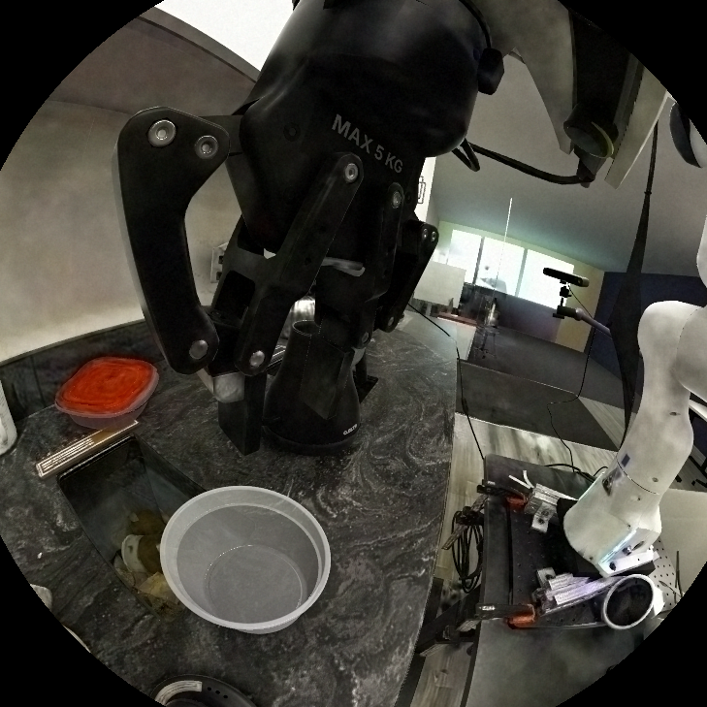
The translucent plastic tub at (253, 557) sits 196 mm from the camera.
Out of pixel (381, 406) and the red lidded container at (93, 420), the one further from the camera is pixel (381, 406).
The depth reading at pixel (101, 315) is 366 mm.
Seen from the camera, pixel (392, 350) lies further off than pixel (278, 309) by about 765 mm.
